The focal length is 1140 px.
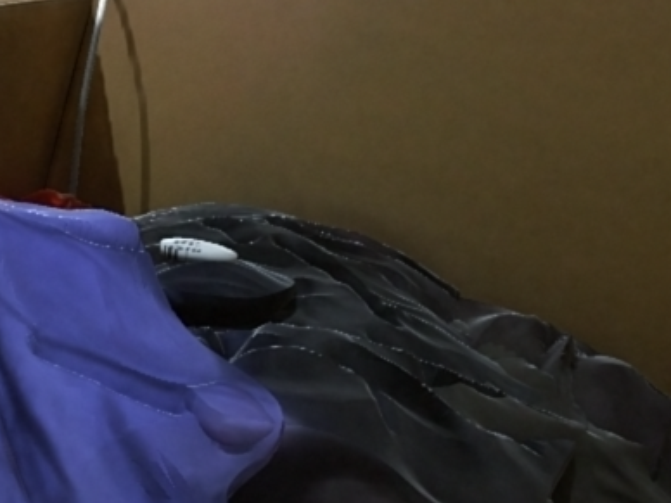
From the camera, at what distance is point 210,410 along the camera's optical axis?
427 mm

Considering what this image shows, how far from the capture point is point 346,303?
601 mm

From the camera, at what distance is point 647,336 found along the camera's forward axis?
867mm

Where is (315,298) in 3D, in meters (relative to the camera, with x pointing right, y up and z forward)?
(-0.011, -0.023, 0.595)

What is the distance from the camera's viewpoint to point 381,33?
0.856m

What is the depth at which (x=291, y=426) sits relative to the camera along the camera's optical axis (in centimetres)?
43.7

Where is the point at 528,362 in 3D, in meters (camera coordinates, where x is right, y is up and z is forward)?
(0.113, -0.065, 0.711)

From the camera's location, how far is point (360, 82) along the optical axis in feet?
2.793

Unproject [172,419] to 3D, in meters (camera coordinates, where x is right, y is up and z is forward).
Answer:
(-0.062, -0.062, 0.429)

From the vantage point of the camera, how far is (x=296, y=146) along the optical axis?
84.7 cm

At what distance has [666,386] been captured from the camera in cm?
87.1

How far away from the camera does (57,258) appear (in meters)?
0.459
